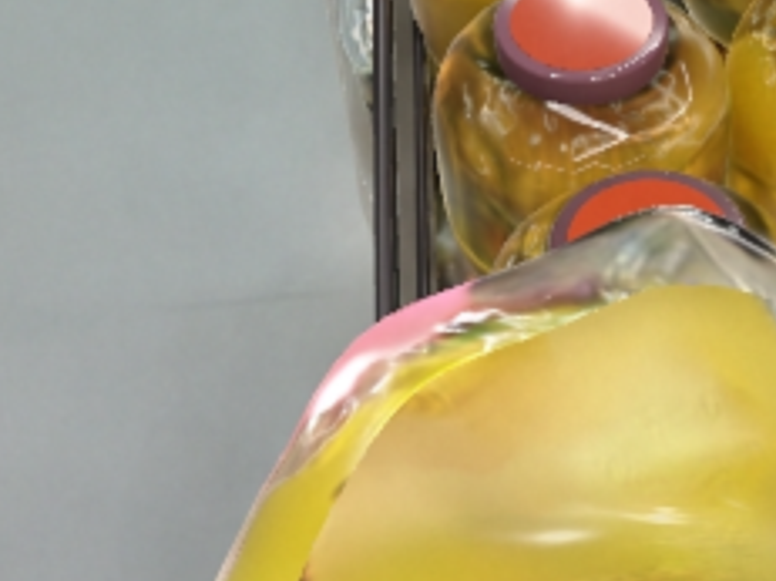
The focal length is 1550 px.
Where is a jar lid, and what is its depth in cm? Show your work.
Pixel: (582, 62)
Endpoints: (493, 36), (667, 36)
Span in pixels = 667 - 493 = 174 px
Actual span ~ 7.1 cm
Depth = focal length * actual span / span in pixels = 1550 * 7.1 / 174 = 63.2 cm
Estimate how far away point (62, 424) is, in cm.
151.9
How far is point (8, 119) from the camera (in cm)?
177.0
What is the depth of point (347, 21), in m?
0.73
